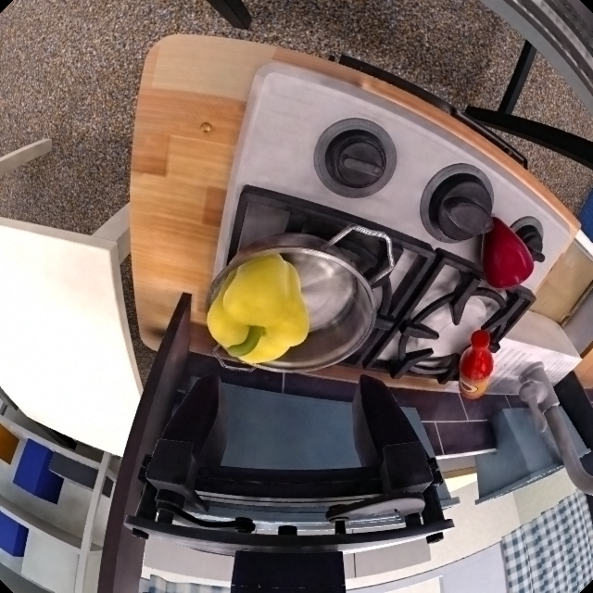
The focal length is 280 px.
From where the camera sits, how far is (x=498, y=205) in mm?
160

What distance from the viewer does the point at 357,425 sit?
0.331ft

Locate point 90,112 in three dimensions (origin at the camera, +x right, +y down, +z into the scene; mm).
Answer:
(-557, -497, 504)

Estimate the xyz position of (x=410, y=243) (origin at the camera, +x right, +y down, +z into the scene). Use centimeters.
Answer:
(7.3, -3.4, 17.0)

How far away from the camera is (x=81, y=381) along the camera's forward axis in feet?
1.350

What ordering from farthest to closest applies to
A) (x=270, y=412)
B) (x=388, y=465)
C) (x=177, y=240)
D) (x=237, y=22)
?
(x=237, y=22)
(x=270, y=412)
(x=177, y=240)
(x=388, y=465)

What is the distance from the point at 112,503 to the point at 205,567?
3.668ft

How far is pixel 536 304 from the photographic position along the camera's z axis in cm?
37.2

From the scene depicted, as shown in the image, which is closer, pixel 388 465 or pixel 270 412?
pixel 388 465

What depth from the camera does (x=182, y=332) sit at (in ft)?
0.727

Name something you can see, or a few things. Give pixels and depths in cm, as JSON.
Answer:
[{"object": "stove knob", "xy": [470, 208], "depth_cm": 14.2}, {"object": "yellow fruit", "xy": [251, 322], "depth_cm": 12.8}, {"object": "faucet", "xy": [565, 445], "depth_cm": 22.0}]

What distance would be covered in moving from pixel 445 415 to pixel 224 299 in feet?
1.069

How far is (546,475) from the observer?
30.2 centimetres

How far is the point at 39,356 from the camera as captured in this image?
372 mm

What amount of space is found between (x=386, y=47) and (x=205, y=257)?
65.1cm

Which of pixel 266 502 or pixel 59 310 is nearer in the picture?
pixel 266 502

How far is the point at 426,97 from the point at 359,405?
0.744 ft

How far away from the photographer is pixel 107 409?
479 millimetres
